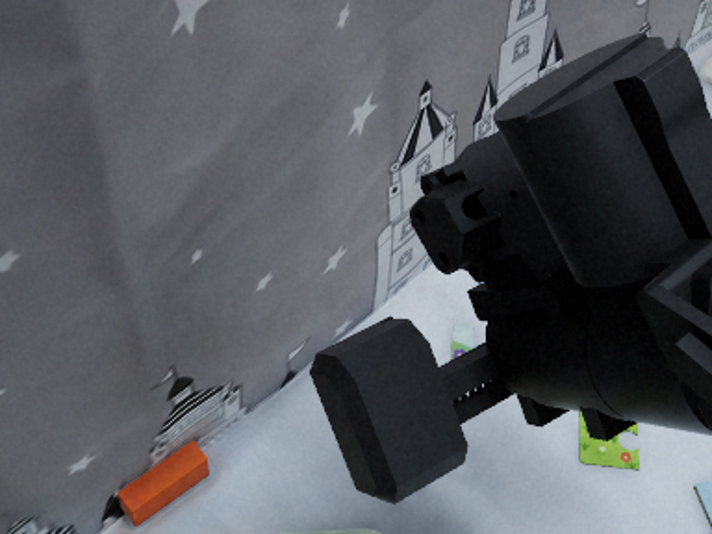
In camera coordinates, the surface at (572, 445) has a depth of 0.760 m.
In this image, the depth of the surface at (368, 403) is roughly 0.411 m.
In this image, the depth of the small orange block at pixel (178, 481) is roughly 0.700 m.
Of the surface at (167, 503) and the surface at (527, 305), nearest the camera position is the surface at (527, 305).
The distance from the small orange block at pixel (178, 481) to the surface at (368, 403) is 0.322 m.
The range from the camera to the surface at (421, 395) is 0.420 m.
